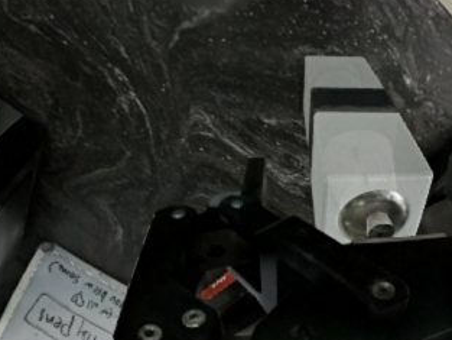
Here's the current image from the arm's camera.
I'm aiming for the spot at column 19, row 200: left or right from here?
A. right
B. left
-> B. left
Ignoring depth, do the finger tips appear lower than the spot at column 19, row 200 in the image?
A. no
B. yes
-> A. no
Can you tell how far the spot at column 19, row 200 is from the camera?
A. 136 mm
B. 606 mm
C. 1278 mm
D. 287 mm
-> D. 287 mm
